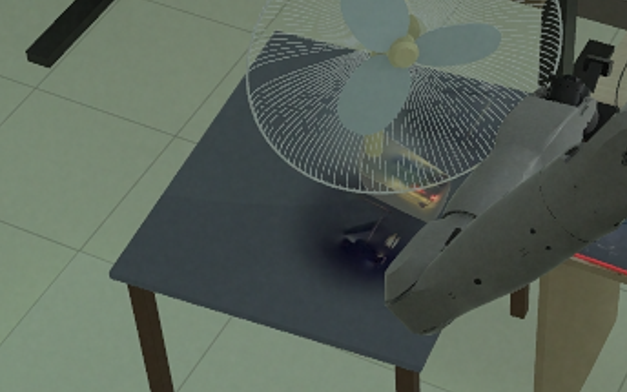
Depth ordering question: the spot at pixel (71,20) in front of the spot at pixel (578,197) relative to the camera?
no
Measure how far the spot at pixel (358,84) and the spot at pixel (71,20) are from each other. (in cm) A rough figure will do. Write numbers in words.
one hundred seventy-four centimetres
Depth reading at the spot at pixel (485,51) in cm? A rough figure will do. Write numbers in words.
two hundred seventy-eight centimetres
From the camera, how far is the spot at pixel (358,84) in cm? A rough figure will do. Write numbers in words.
two hundred seventy-seven centimetres
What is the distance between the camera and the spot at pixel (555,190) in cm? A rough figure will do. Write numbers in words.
two hundred one centimetres
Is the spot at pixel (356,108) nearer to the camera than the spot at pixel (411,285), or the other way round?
the spot at pixel (411,285)
